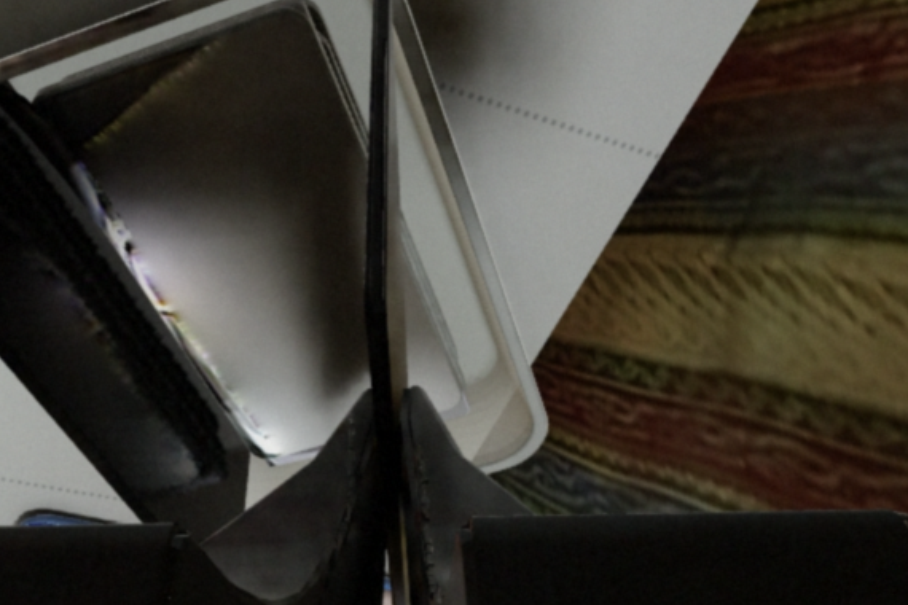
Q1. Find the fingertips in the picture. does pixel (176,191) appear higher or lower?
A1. In the picture, pixel (176,191) appears higher than the fingertips.

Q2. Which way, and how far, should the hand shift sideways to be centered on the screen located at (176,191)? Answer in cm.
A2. 5.7 cm to the left, roughly.

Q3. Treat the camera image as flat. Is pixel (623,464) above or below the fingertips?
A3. Pixel (623,464) appears below the fingertips in the camera image.

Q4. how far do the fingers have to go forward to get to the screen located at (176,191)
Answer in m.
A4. 0.097 m from the fingertips.

